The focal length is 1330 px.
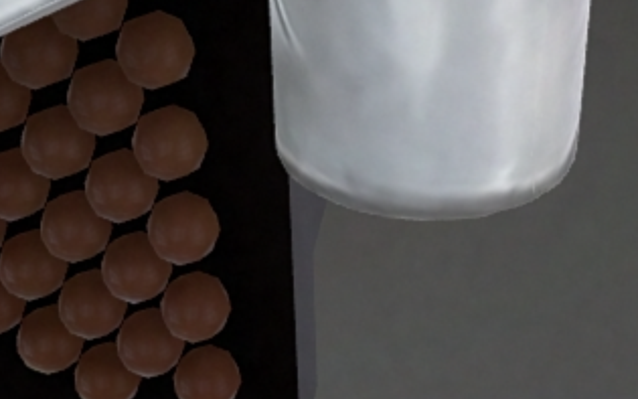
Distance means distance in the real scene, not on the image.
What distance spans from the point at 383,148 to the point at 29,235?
163 millimetres

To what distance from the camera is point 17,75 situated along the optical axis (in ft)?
1.047

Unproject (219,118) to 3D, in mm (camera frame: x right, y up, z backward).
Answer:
(-25, 20, -334)

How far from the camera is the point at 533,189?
229 mm

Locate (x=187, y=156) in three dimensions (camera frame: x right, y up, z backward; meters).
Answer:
(-0.032, 0.010, -0.326)

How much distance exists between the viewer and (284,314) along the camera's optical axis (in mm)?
366

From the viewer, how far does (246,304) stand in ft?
1.202

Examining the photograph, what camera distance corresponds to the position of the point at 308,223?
1.245 ft

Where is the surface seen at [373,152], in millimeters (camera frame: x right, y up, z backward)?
(9, 8, -221)

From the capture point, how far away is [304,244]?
37.4 cm

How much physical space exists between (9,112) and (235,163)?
0.057 meters

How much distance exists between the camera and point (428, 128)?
0.711 ft

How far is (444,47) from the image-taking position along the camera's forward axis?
0.686 ft

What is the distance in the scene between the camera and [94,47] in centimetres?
32.8
